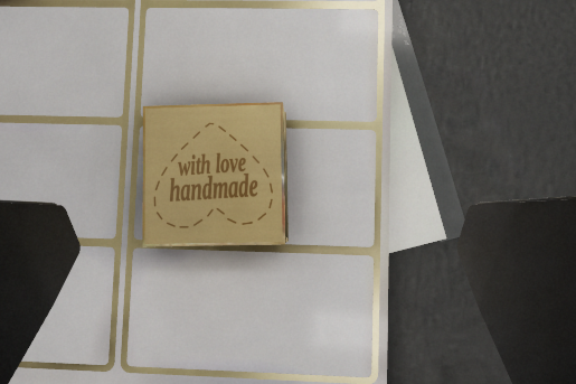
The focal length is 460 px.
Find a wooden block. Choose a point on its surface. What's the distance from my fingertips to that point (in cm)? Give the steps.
Where the fingertips would meet: pixel (267, 224), depth ≈ 8.8 cm
Wooden block: pixel (229, 200), depth ≈ 16.4 cm
Ahead = object depth − fingertip depth = 16.4 − 8.8 = 7.6 cm
Right of the fingertips ≈ -1.8 cm
Down from the fingertips ≈ -0.2 cm
Distance = √(ahead² + right² + down²) = √(7.6² + (-1.8)² + (-0.2)²) = 7.8 cm
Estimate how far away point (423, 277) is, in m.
0.189
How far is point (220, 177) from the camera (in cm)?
16.5
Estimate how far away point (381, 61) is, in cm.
19.1
